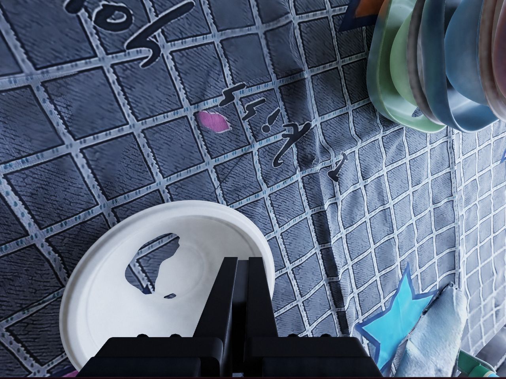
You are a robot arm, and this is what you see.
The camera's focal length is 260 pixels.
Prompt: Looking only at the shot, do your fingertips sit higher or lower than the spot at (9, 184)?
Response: Lower

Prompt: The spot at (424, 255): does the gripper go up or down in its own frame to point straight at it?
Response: Down

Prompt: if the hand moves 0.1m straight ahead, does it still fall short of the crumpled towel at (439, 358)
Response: Yes

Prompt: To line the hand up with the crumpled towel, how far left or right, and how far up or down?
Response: Right 0.277m / down 0.229m

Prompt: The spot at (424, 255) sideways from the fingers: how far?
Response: Right 0.255m

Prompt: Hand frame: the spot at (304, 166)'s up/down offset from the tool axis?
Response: Up 0.054m

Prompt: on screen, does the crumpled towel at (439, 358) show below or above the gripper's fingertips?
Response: Below

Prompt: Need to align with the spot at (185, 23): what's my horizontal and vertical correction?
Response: Left 0.043m / up 0.157m

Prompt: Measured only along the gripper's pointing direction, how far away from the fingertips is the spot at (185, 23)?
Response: 0.078m

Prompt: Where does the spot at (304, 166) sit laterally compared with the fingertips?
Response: Right 0.055m

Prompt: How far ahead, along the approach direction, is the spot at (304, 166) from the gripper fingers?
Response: 0.131m

